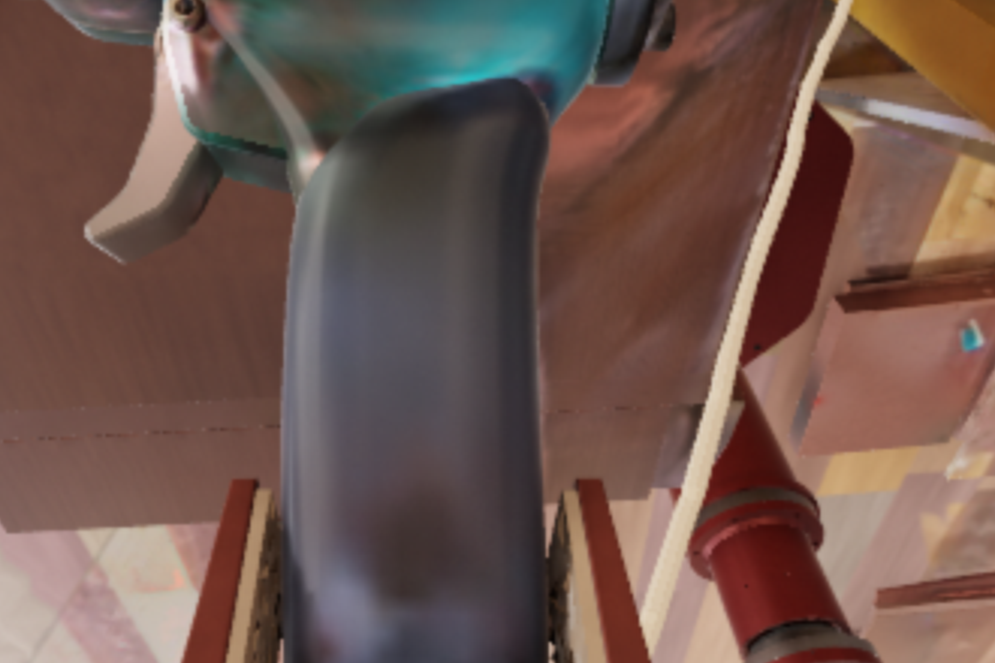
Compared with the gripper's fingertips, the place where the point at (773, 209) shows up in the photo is higher.
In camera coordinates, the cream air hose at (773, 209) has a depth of 396 millimetres.
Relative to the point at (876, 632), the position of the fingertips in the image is higher.
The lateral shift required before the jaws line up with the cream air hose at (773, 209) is 174 millimetres to the right.
